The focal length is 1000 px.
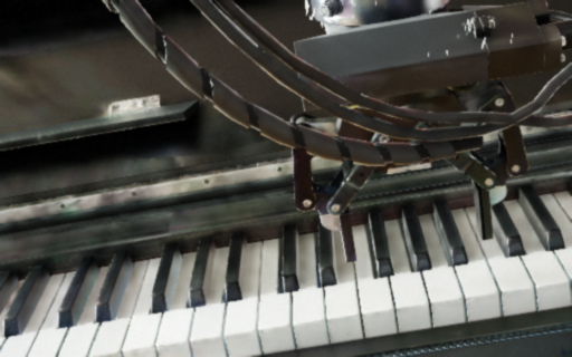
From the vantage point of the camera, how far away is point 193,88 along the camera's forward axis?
0.40 meters

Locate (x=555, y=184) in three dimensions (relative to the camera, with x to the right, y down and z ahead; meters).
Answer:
(0.216, 0.005, 0.799)

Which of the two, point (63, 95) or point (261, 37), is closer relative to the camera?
point (261, 37)

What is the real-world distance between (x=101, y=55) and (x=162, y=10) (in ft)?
0.21

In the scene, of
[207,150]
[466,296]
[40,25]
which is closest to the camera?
[466,296]

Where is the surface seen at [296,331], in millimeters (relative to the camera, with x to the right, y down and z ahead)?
(7, 105, 681)

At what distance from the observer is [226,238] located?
0.81 m

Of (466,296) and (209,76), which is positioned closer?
(209,76)

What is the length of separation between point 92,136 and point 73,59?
76 millimetres

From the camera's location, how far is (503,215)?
75.2cm

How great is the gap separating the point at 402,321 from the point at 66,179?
30.0 centimetres

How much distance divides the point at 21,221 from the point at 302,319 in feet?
0.91

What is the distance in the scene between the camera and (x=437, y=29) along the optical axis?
1.771ft

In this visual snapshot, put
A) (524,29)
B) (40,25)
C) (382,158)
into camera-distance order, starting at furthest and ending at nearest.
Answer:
(40,25), (524,29), (382,158)

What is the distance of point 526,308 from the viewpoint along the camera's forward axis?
675 millimetres

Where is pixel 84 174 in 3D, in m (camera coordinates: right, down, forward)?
(-0.162, -0.003, 0.801)

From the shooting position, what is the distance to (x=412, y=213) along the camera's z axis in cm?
78.9

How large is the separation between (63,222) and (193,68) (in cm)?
45.7

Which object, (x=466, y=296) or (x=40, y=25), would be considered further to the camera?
(x=40, y=25)

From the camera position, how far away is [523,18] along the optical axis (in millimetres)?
535

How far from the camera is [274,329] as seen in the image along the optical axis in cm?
68.0

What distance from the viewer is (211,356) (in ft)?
2.26
